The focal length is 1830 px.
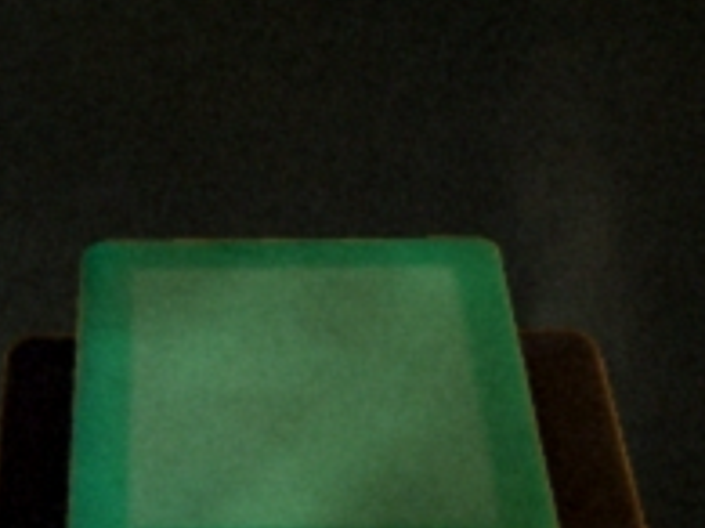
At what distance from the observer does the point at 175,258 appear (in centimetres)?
12.2

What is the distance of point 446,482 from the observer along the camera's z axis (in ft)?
0.36

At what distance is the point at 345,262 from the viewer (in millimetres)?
123

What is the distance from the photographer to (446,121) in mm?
226

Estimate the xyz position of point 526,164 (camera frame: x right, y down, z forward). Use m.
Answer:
(0.022, -0.012, 0.232)

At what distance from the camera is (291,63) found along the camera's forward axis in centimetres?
21.9

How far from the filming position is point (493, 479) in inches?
4.30

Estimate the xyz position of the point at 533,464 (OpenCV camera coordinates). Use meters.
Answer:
(0.011, 0.012, 0.110)

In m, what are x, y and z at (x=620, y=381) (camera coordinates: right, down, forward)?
(0.035, 0.016, 0.250)

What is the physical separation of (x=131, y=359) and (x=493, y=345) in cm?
2.3

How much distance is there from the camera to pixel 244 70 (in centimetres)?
21.9

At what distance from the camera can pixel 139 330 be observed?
117 millimetres

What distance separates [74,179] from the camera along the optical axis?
229 millimetres
